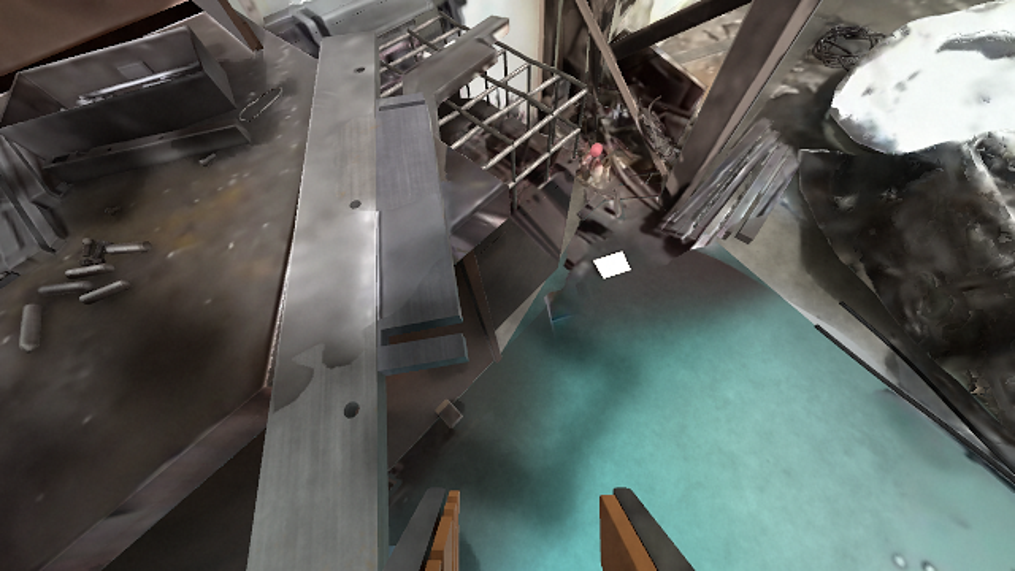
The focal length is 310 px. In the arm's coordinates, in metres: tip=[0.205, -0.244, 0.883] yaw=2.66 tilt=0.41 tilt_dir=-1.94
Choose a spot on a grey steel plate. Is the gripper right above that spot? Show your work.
Grey steel plate: at (416, 303)
Going straight down, the gripper lands at: (525, 453)
Error right in the picture ~ -0.075 m
Error up in the picture ~ 0.104 m
Picture right, in the arm's axes = (cos(yaw), sin(yaw)) = (cos(2.66), sin(2.66)) = (-0.886, 0.463)
Picture up, in the arm's axes = (-sin(yaw), cos(yaw)) = (-0.463, -0.886)
Move = error right * picture right + error up * picture up = -0.075 * (-0.886, 0.463) + 0.104 * (-0.463, -0.886) = (0.018, -0.127) m
Goal = tip + move = (0.205, -0.244) + (0.018, -0.127) = (0.223, -0.371) m
Distance to move = sqrt(0.018**2 + (-0.127)**2) = 0.128 m
Lined up (within 0.02 m)? 0.128 >= 0.02, so no
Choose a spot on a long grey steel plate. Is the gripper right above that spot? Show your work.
Long grey steel plate: at (324, 319)
Going straight down, the gripper lands at: (525, 453)
Error right in the picture ~ -0.138 m
Error up in the picture ~ 0.094 m
Picture right, in the arm's axes = (cos(yaw), sin(yaw)) = (cos(2.66), sin(2.66)) = (-0.886, 0.463)
Picture up, in the arm's axes = (-sin(yaw), cos(yaw)) = (-0.463, -0.886)
Move = error right * picture right + error up * picture up = -0.138 * (-0.886, 0.463) + 0.094 * (-0.463, -0.886) = (0.079, -0.147) m
Goal = tip + move = (0.205, -0.244) + (0.079, -0.147) = (0.284, -0.391) m
Distance to move = sqrt(0.079**2 + (-0.147)**2) = 0.167 m
Lined up (within 0.02 m)? 0.167 >= 0.02, so no
